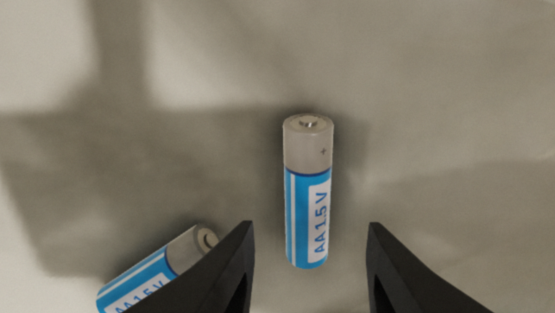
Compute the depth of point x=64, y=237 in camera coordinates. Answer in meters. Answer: Around 0.145 meters.
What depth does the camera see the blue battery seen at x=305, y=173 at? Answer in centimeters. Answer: Around 10.7 centimeters.
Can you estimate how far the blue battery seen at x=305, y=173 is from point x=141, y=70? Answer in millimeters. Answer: Around 54 millimeters.
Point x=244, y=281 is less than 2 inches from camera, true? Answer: No.
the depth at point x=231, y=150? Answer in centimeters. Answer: Around 12.2 centimeters.
